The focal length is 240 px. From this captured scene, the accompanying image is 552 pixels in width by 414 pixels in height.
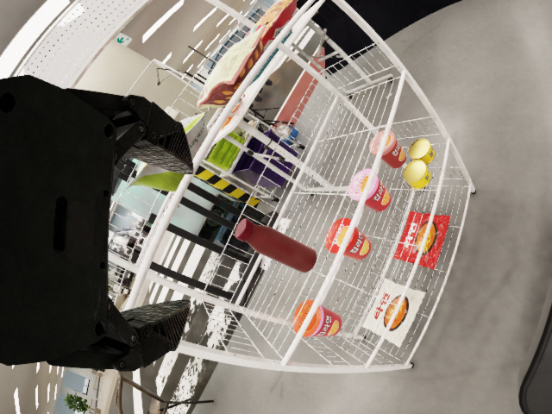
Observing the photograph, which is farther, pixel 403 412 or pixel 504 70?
pixel 504 70

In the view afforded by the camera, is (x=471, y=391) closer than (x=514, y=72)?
Yes

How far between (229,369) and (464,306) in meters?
1.468

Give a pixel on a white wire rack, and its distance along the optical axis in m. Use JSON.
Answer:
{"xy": [215, 126], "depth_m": 0.277}

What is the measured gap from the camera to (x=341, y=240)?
2.058ft

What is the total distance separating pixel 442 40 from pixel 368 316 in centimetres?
183.8

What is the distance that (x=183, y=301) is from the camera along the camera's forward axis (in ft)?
0.534

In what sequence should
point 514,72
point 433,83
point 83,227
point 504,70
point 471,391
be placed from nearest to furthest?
1. point 83,227
2. point 471,391
3. point 514,72
4. point 504,70
5. point 433,83

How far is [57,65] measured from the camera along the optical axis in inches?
12.69

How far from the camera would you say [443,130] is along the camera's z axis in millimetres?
554

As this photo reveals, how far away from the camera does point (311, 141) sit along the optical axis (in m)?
2.030

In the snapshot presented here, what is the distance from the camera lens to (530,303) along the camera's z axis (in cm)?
39.1

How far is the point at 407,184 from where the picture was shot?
3.360 ft

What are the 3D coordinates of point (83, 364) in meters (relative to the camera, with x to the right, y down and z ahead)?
(-0.077, 0.063, 0.060)

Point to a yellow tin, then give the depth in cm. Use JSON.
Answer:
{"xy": [419, 146], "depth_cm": 61.9}

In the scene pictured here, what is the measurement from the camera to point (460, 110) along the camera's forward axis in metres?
0.893

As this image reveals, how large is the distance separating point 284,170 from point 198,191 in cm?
66.2

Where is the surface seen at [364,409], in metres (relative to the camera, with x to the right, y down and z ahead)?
(0.330, 0.755, 0.642)

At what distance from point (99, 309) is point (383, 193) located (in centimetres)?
69.6
